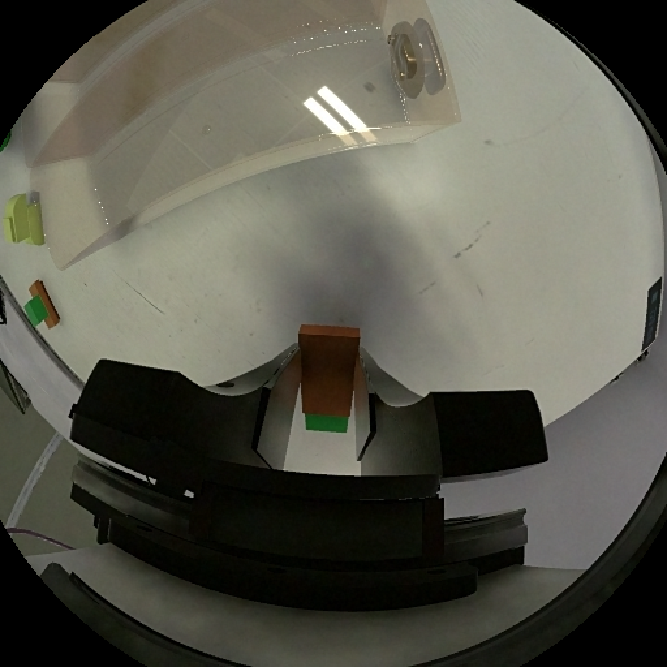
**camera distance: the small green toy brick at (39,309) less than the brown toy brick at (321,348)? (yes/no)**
No.

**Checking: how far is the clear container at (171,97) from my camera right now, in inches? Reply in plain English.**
The distance from the camera to the clear container at (171,97) is 3.7 in.

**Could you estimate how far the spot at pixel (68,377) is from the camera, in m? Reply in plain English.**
The estimated depth of the spot at pixel (68,377) from the camera is 0.278 m.

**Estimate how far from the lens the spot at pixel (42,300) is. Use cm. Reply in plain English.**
The camera is separated from the spot at pixel (42,300) by 17.7 cm.

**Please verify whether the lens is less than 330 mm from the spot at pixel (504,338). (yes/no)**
Yes.

